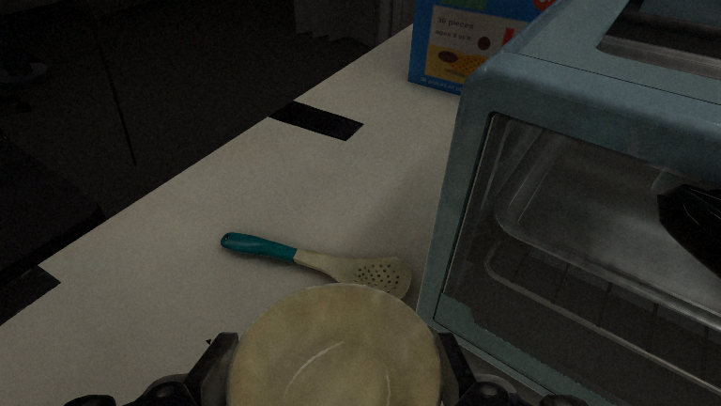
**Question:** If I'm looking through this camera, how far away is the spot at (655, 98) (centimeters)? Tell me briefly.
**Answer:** Looks like 11.6 cm.

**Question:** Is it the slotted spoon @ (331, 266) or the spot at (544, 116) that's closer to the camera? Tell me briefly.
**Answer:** That would be the spot at (544, 116).

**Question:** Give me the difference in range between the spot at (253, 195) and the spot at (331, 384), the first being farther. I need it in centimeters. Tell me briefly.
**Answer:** I'd say 20.1 cm.

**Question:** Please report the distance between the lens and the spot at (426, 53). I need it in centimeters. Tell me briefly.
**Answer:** 51.2 cm, roughly.

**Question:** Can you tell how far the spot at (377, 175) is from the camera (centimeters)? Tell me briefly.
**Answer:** 40.1 cm, roughly.

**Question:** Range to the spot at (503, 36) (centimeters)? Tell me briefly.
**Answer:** 45.0 cm, roughly.

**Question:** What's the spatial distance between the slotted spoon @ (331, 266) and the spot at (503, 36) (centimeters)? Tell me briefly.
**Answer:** 34.2 cm or so.

